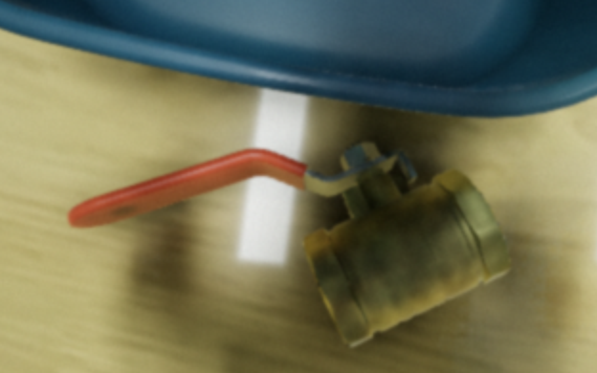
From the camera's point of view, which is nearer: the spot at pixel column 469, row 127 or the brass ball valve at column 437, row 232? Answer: brass ball valve at column 437, row 232
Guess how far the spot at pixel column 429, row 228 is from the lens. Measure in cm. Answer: 12.2
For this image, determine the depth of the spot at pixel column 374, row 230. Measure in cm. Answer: 12.6
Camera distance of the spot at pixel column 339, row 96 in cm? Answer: 8.5
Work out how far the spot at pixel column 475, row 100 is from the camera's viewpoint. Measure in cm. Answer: 8.3
